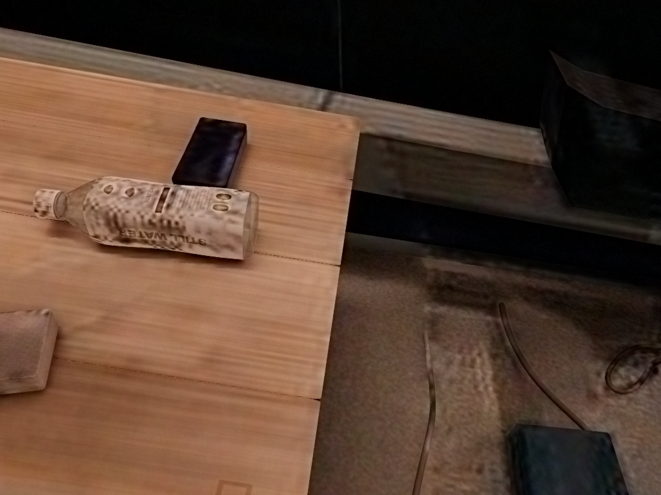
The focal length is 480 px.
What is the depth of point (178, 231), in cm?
45.7
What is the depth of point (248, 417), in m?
0.38
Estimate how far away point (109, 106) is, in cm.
64.8
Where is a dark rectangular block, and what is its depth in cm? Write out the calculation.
Pixel: (204, 149)
Opposite edges: (186, 146), (239, 164)
Span in the image = √((239 − 186)² + (164 − 146)²) = 56 px
True span ≈ 6.5 cm
Distance = focal length × true span / span in the image = 480 × 6.5 / 56 = 55.7 cm
